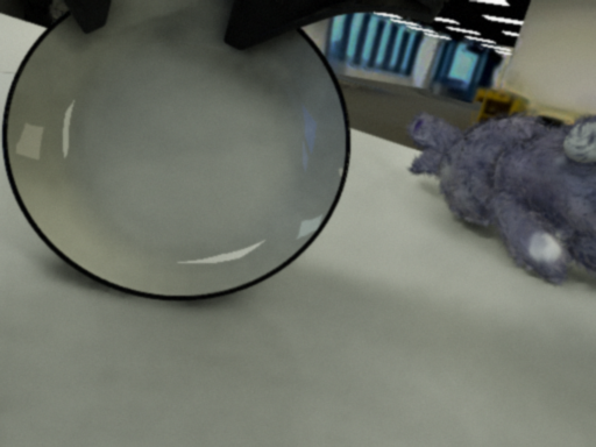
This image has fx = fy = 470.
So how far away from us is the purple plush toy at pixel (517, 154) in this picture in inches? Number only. 16
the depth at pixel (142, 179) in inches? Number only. 11
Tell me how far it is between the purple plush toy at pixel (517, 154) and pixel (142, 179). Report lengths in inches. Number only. 12
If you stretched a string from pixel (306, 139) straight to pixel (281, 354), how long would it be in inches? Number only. 5
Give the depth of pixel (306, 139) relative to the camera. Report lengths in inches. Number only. 11
